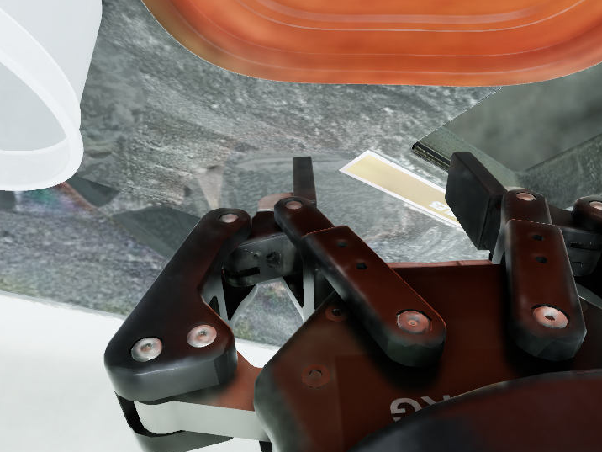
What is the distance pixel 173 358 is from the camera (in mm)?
77

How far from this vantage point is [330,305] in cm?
9.2

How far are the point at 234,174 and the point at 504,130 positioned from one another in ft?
1.050

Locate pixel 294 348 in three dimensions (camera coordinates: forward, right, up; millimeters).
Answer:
(82, -1, -23)

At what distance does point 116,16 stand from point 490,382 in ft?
0.702

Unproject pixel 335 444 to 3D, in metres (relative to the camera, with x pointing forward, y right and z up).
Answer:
(0.065, 0.005, -0.033)

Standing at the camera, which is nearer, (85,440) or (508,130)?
(85,440)

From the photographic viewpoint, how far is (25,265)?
0.971ft

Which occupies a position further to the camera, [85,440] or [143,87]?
[85,440]

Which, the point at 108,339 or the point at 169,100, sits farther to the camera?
the point at 108,339

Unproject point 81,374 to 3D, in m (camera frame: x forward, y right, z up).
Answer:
(0.312, -0.159, -0.107)

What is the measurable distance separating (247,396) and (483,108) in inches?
19.91

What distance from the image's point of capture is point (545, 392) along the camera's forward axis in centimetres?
4.2

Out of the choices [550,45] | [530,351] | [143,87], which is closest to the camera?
[530,351]

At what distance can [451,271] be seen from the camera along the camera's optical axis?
0.100 meters

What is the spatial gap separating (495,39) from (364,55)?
43 millimetres

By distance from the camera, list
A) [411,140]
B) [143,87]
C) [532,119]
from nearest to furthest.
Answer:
[143,87], [411,140], [532,119]

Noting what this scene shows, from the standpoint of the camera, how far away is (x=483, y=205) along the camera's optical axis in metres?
0.138

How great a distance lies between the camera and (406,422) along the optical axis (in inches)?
1.87

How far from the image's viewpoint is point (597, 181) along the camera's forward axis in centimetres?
30.7

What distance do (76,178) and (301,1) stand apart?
0.884 feet

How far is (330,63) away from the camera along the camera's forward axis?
0.489 feet

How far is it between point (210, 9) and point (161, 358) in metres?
0.111
